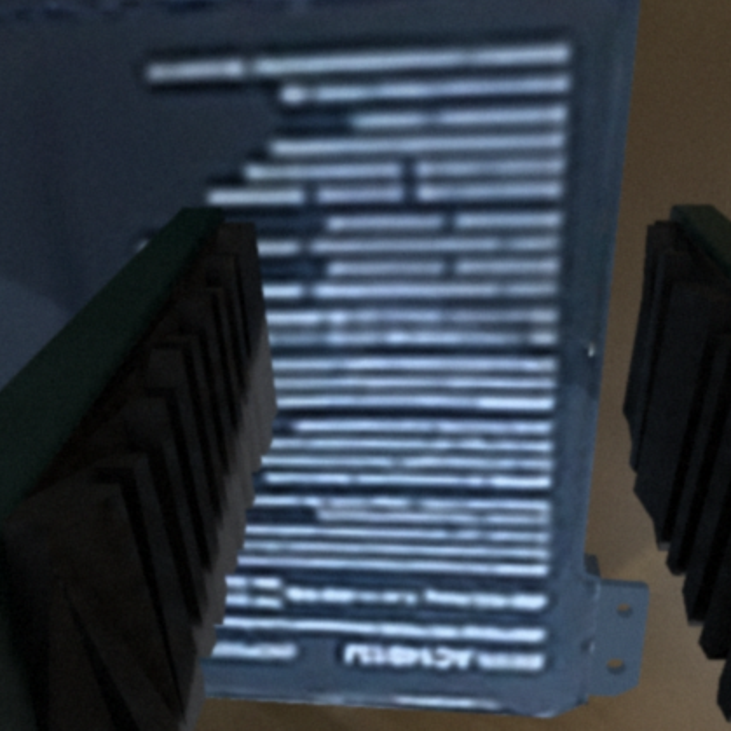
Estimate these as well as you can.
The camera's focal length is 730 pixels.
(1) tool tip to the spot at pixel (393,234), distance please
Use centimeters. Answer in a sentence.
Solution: The straight-line distance between the gripper tips and the spot at pixel (393,234) is 1.1 cm.
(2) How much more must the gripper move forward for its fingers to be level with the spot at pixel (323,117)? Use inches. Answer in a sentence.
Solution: Measured along the approach axis, the fingertips are short of the spot at pixel (323,117) by 0.4 in.
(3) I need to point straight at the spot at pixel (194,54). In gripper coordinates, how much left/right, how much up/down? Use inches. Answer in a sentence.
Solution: To line the gripper up with the spot at pixel (194,54) in its own frame, it should move 1.0 in left and 1.0 in up.
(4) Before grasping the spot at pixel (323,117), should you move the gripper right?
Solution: No.
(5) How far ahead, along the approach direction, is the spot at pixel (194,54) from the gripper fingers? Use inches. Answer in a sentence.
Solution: Along where the gripper points, the separation between its tips and the spot at pixel (194,54) is 0.5 in.
